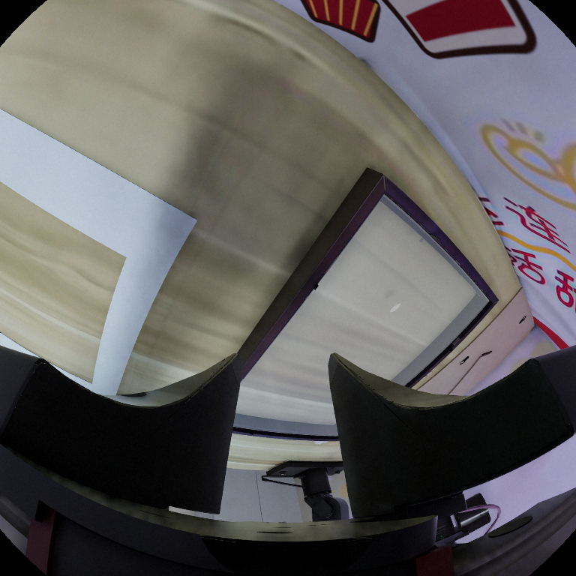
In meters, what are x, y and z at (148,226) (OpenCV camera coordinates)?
(-0.092, -0.041, 0.151)

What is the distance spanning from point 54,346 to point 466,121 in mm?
392

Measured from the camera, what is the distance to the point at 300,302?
0.179 metres

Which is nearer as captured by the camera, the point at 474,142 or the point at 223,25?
the point at 223,25

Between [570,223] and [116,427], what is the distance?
0.662 ft

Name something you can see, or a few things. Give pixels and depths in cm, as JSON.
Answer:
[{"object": "white mat insert", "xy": [139, 213], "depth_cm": 14.5}, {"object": "pinkish beige panel", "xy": [510, 319], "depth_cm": 30.6}]

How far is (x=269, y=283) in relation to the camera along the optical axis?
19.5cm

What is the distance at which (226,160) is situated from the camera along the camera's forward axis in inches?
5.48

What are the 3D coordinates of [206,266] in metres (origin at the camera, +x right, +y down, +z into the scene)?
(-0.058, -0.015, 0.178)

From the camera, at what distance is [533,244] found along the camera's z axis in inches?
6.62

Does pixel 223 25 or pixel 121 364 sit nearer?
pixel 223 25

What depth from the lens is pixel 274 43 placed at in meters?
0.101

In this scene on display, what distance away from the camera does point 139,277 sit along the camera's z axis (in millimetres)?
170

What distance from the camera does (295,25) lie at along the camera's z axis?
94 millimetres

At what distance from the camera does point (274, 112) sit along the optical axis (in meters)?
0.127

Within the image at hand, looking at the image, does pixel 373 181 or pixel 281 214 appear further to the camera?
pixel 281 214

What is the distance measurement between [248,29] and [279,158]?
0.283 ft

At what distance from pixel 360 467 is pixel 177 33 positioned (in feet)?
0.734
